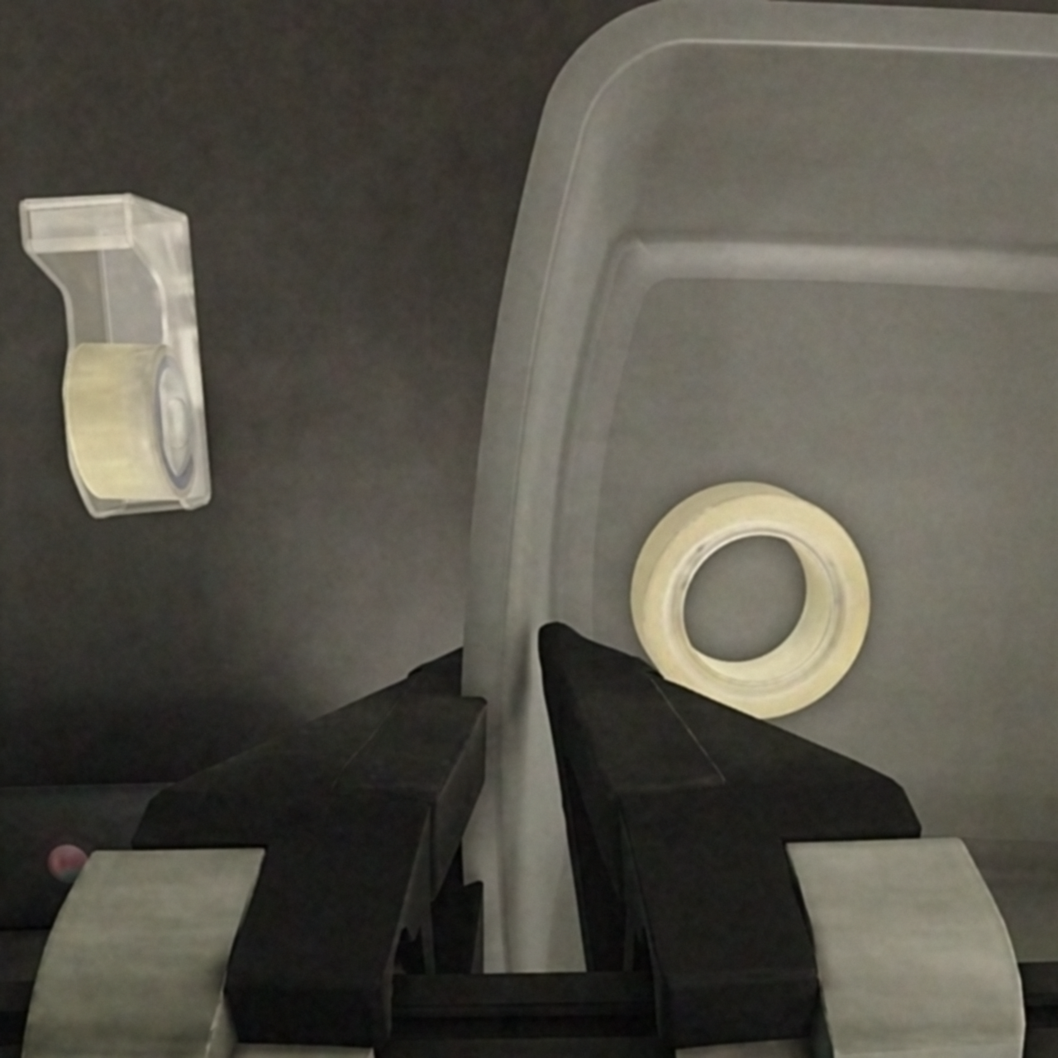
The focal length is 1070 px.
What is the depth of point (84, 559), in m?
0.297
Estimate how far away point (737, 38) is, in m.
0.118
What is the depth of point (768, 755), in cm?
10.2
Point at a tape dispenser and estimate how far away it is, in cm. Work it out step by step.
Location: (104, 288)
Edge pixels: (101, 195), (129, 514)
Size in pixels = √((129 - 101)² + (514 - 195)²) = 320 px
Physical size ≈ 8.4 cm
Distance from the camera = focal length · physical size / size in pixels = 1070 · 8.4 / 320 = 28.1 cm
